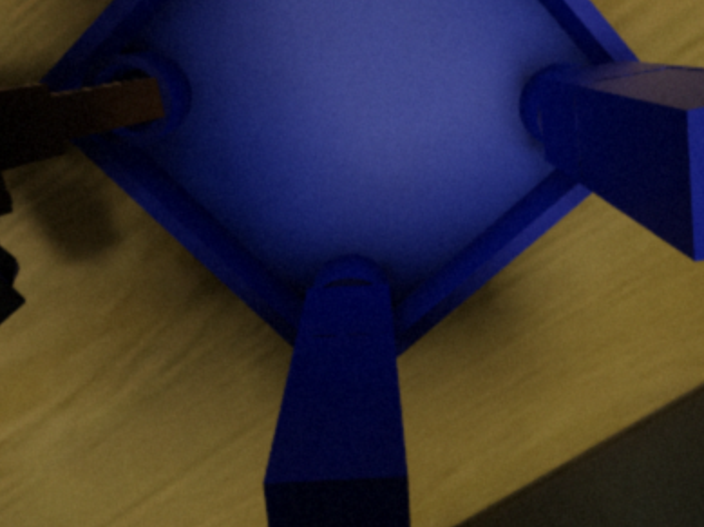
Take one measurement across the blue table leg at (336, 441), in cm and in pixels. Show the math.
Real size ≈ 2.9 cm
Edges: (271, 445), (403, 438)
Size in pixels = sqrt((403 - 271)^2 + (445 - 438)^2) = 132 px
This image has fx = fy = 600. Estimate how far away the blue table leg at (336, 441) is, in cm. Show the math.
Distance from the camera = focal length * real size / size in pixels = 600 * 2.9 / 132 = 13.2 cm
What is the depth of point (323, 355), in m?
0.171
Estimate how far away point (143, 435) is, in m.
0.273
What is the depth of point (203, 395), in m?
0.268
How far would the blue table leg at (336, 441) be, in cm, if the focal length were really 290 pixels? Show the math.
Distance from the camera = focal length * real size / size in pixels = 290 * 2.9 / 132 = 6.4 cm
